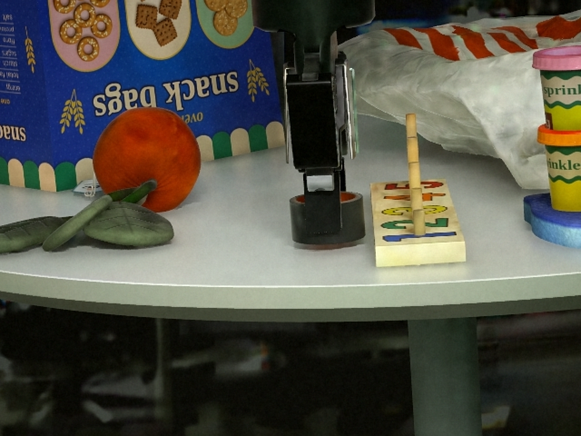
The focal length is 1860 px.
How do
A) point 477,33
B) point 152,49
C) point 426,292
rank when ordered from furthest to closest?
point 477,33 → point 152,49 → point 426,292

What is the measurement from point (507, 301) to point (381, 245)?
0.283ft

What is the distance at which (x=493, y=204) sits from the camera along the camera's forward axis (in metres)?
1.265

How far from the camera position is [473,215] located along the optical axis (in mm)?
1232

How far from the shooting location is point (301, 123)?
3.587 feet

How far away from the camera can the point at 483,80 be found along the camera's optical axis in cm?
133.2

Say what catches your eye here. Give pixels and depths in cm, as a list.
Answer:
- wooden number peg board [400,208]: 120.5 cm
- blue sponge [546,221]: 113.6 cm

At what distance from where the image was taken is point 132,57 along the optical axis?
1.474m

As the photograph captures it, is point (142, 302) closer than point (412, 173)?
Yes

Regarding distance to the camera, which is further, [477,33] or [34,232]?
[477,33]

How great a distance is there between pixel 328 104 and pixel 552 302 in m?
0.173

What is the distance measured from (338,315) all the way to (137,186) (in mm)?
274

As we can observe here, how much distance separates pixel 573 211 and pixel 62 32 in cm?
46.7

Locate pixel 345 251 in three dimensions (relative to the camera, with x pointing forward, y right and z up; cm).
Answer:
(115.0, 3.4, -2.0)

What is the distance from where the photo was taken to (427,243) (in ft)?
3.584

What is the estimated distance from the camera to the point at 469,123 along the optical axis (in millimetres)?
1386

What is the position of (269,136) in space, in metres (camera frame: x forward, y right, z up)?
(1.579, -0.018, 0.069)

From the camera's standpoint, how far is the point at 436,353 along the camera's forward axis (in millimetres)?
1510
